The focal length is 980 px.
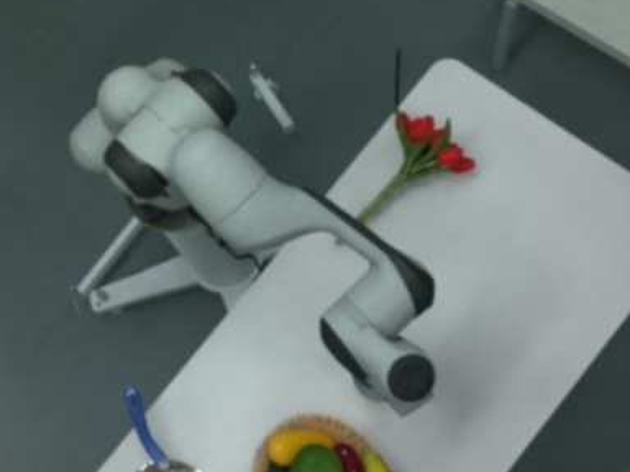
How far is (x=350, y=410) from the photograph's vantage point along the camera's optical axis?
1.879 m

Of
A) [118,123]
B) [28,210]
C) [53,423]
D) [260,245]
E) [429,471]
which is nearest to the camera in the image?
[260,245]

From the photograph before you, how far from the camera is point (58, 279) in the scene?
278.9cm

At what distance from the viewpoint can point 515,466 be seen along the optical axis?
2.556 m

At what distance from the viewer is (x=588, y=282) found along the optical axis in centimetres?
191.4

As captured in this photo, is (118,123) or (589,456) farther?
(589,456)

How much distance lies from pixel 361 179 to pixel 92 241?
1103 mm

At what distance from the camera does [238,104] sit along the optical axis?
2.899m

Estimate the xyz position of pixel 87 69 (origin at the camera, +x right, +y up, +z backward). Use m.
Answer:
(-0.701, 0.516, -2.973)

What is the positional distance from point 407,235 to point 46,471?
4.285 feet

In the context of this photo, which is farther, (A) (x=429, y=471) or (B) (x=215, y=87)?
(A) (x=429, y=471)

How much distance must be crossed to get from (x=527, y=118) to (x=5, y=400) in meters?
1.621

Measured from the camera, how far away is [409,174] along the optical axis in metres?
1.940

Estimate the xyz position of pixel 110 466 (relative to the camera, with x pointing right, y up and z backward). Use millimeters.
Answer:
(-396, -449, -1881)

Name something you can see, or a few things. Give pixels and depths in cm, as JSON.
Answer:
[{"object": "green vegetable", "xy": [314, 469], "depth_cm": 176.1}, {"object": "woven tan basket", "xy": [338, 433], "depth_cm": 184.9}, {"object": "red flowers", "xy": [429, 148], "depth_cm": 196.9}]

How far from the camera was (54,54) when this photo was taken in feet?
9.835

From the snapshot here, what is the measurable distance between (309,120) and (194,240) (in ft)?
2.634

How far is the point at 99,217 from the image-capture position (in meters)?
2.833
